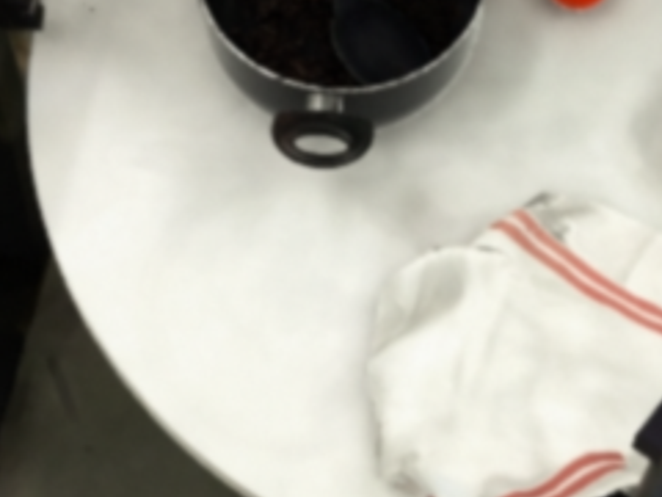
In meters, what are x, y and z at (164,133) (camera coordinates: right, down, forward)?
(-0.142, -0.098, 1.874)

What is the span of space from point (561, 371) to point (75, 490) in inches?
36.33

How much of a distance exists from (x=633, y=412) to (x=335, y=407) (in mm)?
241

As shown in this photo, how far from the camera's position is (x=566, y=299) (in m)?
1.778

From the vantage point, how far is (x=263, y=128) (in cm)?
187.6

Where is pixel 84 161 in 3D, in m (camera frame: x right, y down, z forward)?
(-0.209, -0.074, 1.863)

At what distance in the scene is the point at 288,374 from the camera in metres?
1.787

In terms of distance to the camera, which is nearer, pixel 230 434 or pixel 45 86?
pixel 230 434

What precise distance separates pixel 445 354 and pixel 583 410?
11.8cm

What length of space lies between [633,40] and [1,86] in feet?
2.205

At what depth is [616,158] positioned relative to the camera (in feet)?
6.121

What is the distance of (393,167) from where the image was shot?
186.2 centimetres

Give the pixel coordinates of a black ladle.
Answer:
(362, 51)

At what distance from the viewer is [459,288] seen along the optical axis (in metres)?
1.762

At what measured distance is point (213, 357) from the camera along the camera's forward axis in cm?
179.3

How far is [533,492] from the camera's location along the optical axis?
170.9 centimetres

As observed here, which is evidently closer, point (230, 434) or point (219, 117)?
point (230, 434)
